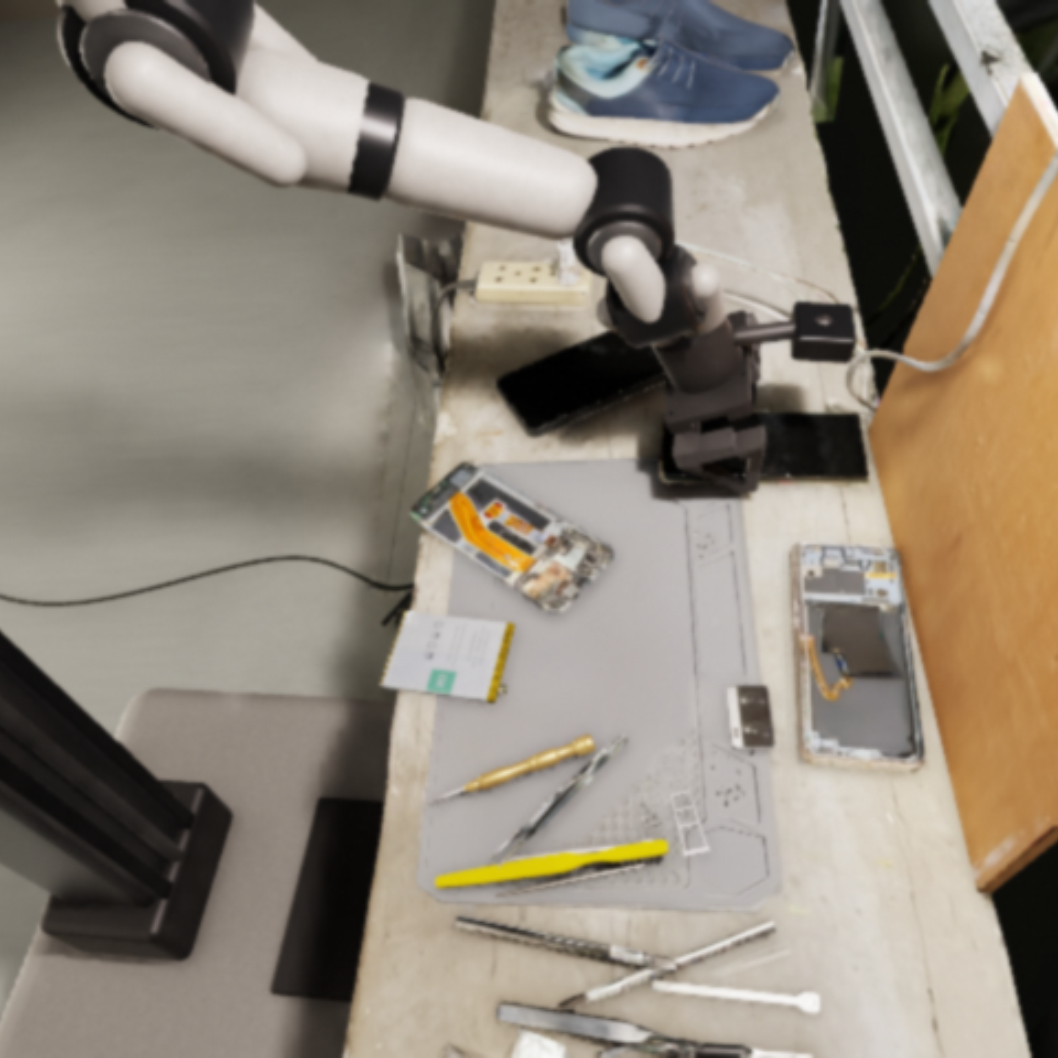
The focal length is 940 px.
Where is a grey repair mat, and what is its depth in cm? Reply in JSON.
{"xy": [677, 556], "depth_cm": 73.9}
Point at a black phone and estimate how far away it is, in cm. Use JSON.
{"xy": [602, 371], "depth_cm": 86.1}
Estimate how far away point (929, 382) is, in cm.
66.7
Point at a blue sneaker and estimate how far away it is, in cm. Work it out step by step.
Pixel: (589, 87)
Endpoints: (553, 69), (777, 86)
Apparent size = √((777 - 553)² + (86 - 69)²) = 225 px
True size ≈ 26.4 cm
Depth = focal length · true size / apparent size = 940 · 26.4 / 225 = 110.3 cm
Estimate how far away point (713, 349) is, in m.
0.671
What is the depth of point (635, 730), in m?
0.654
